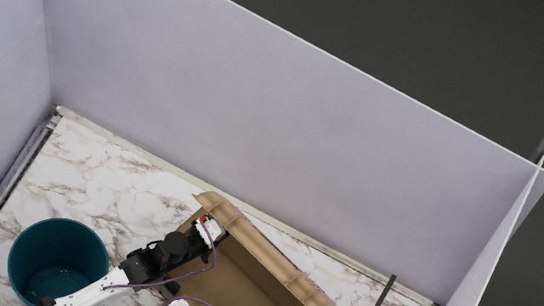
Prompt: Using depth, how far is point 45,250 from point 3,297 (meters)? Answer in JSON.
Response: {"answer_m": 0.18}

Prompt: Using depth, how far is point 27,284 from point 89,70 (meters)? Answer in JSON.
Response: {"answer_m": 0.57}

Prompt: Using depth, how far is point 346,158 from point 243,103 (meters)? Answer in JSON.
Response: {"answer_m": 0.28}

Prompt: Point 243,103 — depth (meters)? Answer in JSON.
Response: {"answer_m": 3.70}

